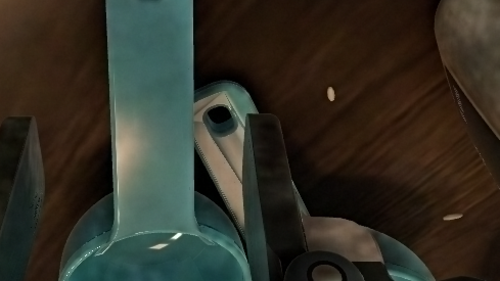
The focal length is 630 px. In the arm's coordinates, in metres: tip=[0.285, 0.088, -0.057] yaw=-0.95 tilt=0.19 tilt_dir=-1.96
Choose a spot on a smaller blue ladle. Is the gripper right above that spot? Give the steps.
Smaller blue ladle: pixel (117, 269)
Spot straight below the gripper: (135, 61)
Gap right in the picture ≈ -0.010 m
Gap up in the picture ≈ -0.102 m
Picture right, in the arm's axes = (cos(yaw), sin(yaw)) = (cos(-0.95), sin(-0.95)) = (0.582, -0.813)
Picture up, in the arm's axes = (-sin(yaw), cos(yaw)) = (0.813, 0.582)
Move = gap right × picture right + gap up × picture up = -0.010 × (0.582, -0.813) + (-0.102) × (0.813, 0.582) = (-0.089, -0.051) m
Target = tip + move = (0.285, 0.088) + (-0.089, -0.051) = (0.196, 0.037) m
Length of the move = √((-0.089)² + (-0.051)²) = 0.103 m
Lined up (within 0.02 m)? 0.103 ≥ 0.02, so no
